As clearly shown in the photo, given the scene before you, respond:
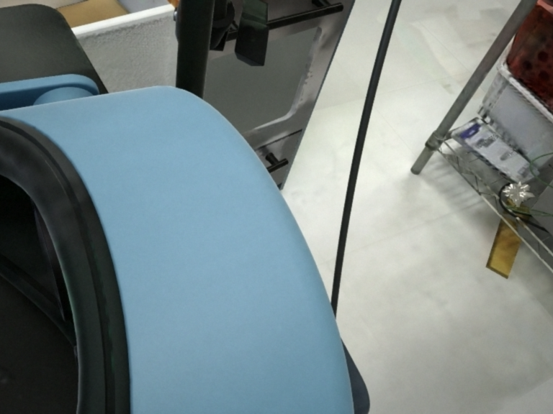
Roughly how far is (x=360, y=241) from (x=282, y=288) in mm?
1091

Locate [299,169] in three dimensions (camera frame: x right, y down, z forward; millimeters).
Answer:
(54, -87, 1304)

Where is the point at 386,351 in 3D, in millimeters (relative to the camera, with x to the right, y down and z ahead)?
(210, 277, 1073)

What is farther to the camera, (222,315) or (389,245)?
(389,245)

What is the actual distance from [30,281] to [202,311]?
110 millimetres

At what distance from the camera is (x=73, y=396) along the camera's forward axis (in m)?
0.206

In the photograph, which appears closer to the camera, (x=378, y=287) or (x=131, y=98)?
(x=131, y=98)

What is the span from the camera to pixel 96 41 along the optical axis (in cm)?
59.5

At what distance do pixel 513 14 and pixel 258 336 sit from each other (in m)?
1.075

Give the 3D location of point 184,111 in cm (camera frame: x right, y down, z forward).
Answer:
(-2.9, -3.1, 17.5)

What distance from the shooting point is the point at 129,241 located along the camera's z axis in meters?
0.138

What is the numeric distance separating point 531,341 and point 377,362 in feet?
1.148

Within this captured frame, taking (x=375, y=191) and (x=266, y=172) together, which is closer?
(x=266, y=172)

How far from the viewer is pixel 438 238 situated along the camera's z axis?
1.274 meters

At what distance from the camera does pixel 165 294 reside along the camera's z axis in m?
0.133

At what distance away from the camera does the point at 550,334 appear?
3.891ft

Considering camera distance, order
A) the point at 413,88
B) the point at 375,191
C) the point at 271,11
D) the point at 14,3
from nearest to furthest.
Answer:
the point at 14,3 → the point at 271,11 → the point at 375,191 → the point at 413,88

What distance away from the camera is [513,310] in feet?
3.942

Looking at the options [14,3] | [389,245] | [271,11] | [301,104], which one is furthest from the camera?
[389,245]

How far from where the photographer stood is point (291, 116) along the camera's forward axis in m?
1.023

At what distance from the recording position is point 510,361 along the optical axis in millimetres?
1124

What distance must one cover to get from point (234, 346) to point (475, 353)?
1093 mm

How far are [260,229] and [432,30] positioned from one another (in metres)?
1.816
